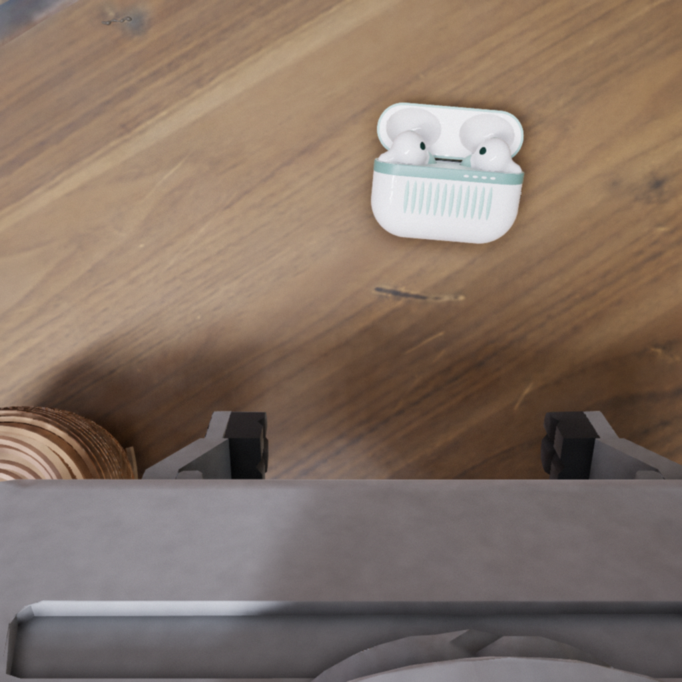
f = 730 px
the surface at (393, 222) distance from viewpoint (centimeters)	30
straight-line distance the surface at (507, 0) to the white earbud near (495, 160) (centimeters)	9
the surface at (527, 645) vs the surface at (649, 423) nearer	surface at (527, 645)
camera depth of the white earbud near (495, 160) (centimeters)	29
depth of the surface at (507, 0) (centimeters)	32
